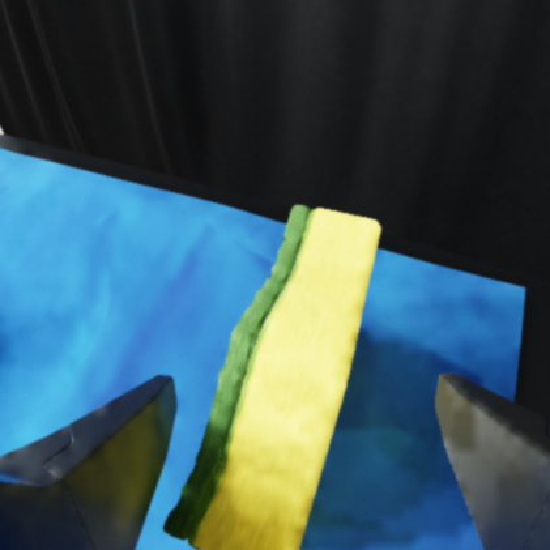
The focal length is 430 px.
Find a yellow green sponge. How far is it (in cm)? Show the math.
Pixel: (281, 431)
Opposite edges: (223, 366), (342, 402)
Span in the image = sqrt((342 - 223)^2 + (402 - 366)^2) = 124 px
Actual span: about 2.9 cm
Distance from the camera = focal length * actual span / span in the image = 430 * 2.9 / 124 = 10.1 cm
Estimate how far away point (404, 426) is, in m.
0.158
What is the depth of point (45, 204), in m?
0.234
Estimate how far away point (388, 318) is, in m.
0.191
